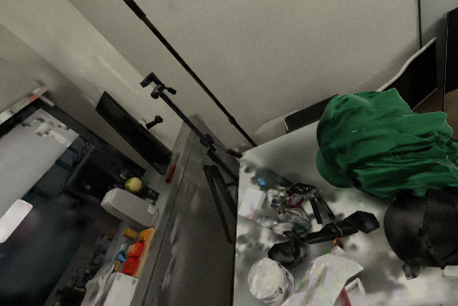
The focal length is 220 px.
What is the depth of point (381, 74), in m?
1.601
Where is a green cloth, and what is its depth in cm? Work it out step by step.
Location: (354, 131)
Endpoints: (396, 90), (398, 192)
Size in pixels = sqrt((398 - 396)^2 + (192 - 90)^2) = 102 px
Actual size: about 32.7 cm
Distance = focal length * actual size / size in pixels = 220 * 32.7 / 102 = 70.5 cm
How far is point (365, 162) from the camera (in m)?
0.669
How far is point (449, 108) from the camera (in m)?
1.610
